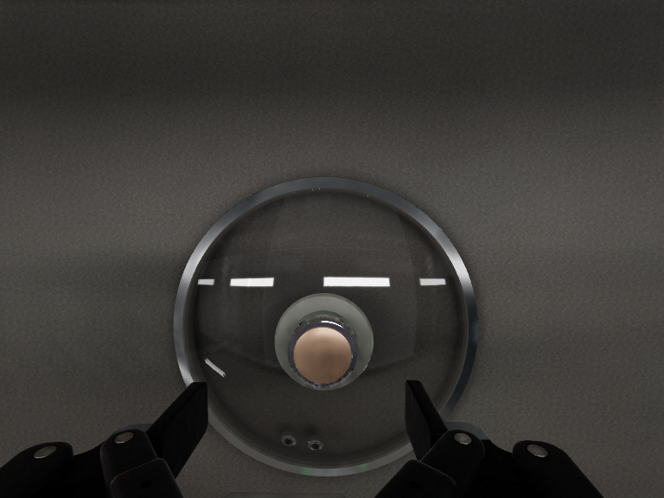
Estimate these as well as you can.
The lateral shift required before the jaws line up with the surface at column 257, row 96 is 0.050 m left.
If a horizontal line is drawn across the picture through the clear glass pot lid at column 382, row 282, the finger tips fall below it.
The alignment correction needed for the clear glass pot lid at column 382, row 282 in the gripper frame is 0.048 m right and 0.037 m up.
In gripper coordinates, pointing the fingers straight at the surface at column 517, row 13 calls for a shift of 0.155 m right and 0.244 m up.
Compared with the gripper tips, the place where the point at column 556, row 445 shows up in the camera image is lower.
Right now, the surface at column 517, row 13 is 0.311 m from the gripper tips.
